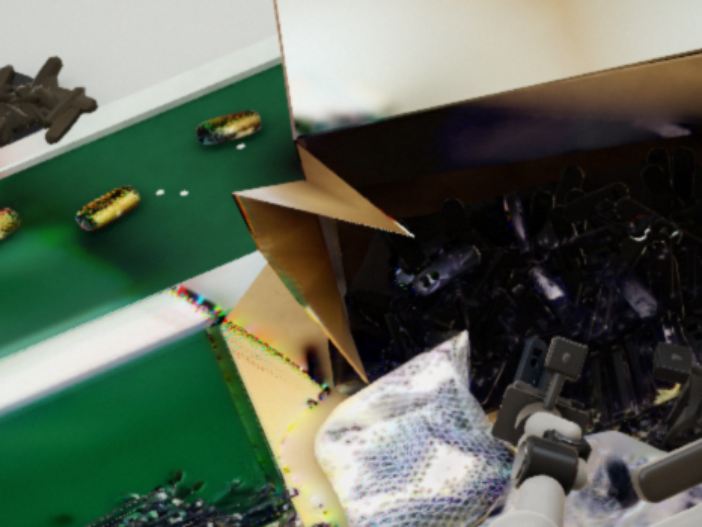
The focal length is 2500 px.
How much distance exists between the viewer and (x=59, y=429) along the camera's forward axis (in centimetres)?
324.7

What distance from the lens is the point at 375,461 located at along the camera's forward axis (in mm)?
3008

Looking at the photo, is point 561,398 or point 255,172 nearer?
point 561,398

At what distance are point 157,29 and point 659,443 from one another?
1.150 m

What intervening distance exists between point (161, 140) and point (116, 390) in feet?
1.578

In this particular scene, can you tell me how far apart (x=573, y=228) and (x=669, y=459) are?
959 mm

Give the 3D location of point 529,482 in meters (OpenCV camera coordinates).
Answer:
(0.196, 0.241, 2.747)

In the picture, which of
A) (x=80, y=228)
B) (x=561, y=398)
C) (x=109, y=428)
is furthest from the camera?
(x=80, y=228)

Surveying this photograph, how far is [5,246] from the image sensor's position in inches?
138.54

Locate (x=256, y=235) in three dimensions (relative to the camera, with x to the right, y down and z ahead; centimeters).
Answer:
(-11.5, -3.4, 306.6)

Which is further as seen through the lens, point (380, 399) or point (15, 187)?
point (15, 187)

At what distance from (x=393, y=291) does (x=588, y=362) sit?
0.864ft

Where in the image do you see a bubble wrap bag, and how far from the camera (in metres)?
[421,456], 2.993 metres

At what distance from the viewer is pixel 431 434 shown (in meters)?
3.008

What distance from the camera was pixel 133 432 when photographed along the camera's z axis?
10.562 ft

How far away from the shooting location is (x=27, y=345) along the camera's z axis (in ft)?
11.078

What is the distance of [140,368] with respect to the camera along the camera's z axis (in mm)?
3295

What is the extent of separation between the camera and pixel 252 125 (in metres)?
3.571
